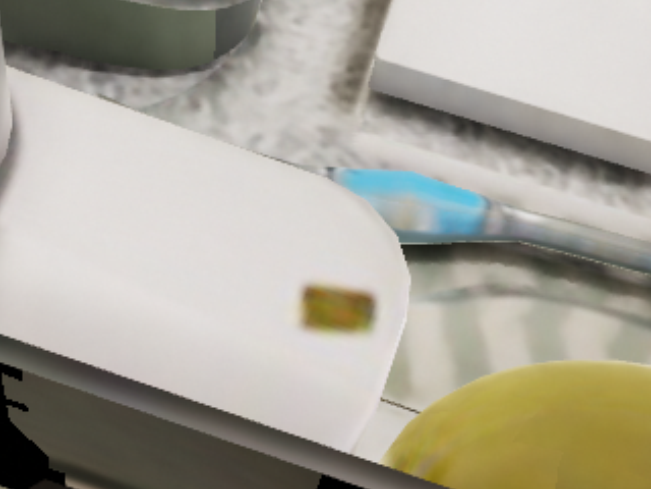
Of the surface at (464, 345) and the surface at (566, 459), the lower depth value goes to the surface at (566, 459).
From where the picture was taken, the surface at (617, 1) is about 27 centimeters away.
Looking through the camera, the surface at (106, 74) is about 26 centimeters away.
